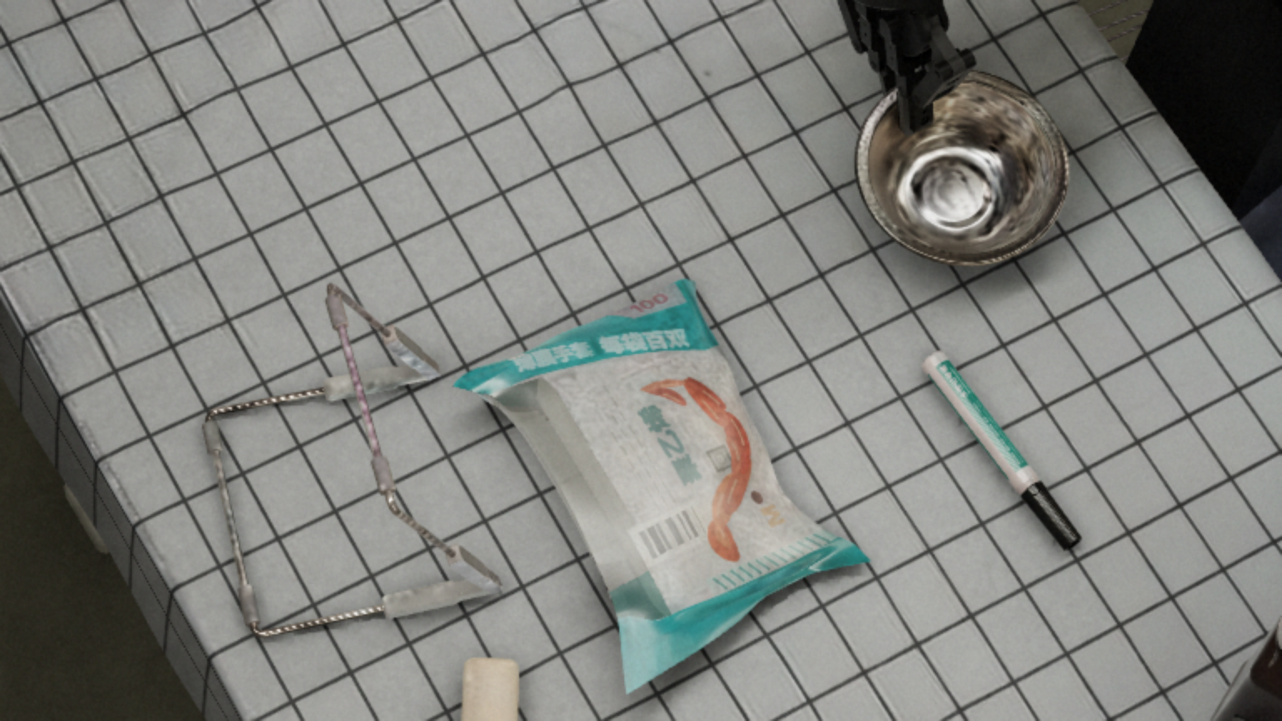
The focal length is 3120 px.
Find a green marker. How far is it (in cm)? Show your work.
Location: (990, 438)
Endpoints: (929, 355), (1029, 487)
Size in pixels = sqrt((1029 - 929)^2 + (487 - 355)^2) = 166 px
Actual size ≈ 10.4 cm
Distance from the camera = focal length * actual size / size in pixels = 3120 * 10.4 / 166 = 195.5 cm
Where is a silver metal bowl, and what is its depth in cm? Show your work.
Location: (987, 209)
Endpoints: (859, 193), (1066, 149)
Size in pixels = sqrt((1066 - 859)^2 + (193 - 149)^2) = 212 px
Actual size ≈ 13.5 cm
Distance from the camera = focal length * actual size / size in pixels = 3120 * 13.5 / 212 = 198.7 cm
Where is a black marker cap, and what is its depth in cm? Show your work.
Location: (1060, 534)
Endpoints: (1029, 487), (1073, 547)
Size in pixels = sqrt((1073 - 1029)^2 + (547 - 487)^2) = 74 px
Actual size ≈ 4.5 cm
Distance from the camera = focal length * actual size / size in pixels = 3120 * 4.5 / 74 = 189.7 cm
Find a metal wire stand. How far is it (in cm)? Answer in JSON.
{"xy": [401, 601], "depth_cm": 185.3}
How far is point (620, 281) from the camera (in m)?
1.961
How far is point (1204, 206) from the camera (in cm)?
201.6
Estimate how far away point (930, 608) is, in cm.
188.7
